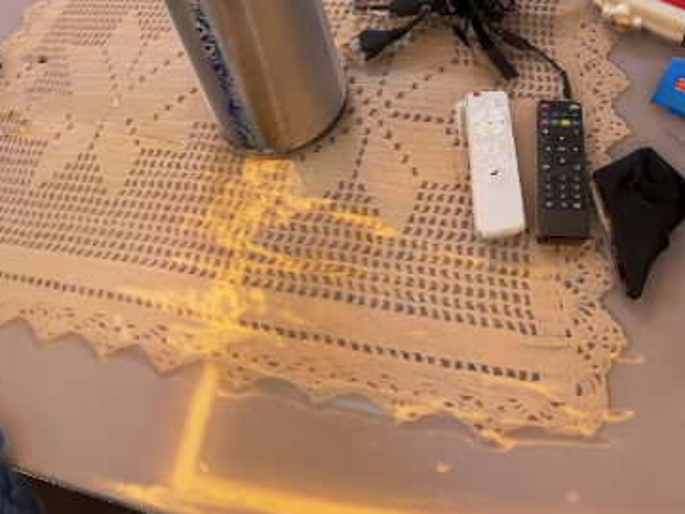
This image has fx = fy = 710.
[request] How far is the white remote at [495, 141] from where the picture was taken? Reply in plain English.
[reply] Approximately 59.5 centimetres.
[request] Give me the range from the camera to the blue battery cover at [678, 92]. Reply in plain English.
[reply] Close to 59.3 centimetres.
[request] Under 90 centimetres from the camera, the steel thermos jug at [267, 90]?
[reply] Yes.
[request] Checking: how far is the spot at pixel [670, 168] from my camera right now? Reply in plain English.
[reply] The spot at pixel [670, 168] sits about 55.9 centimetres away.
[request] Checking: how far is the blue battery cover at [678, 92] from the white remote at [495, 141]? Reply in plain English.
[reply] ~18.6 centimetres
